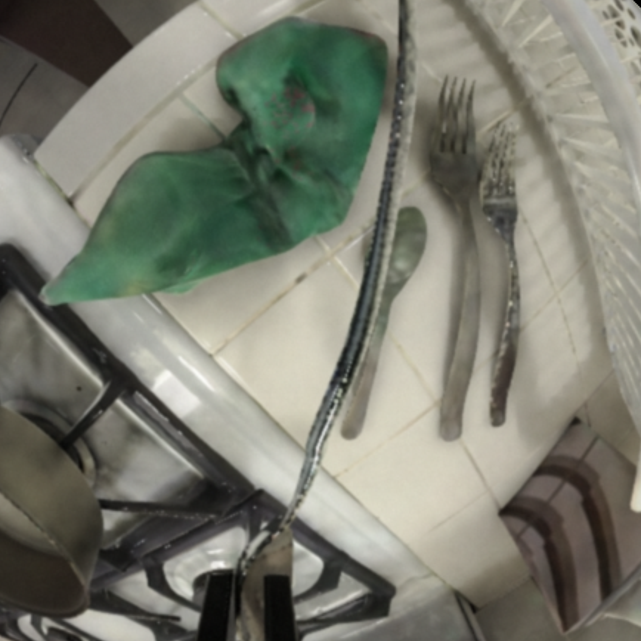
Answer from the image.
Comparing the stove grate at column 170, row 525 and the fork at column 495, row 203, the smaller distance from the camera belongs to the fork.
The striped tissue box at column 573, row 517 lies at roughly 18.4 cm from the camera.
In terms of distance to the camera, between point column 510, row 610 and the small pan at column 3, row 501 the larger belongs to point column 510, row 610.
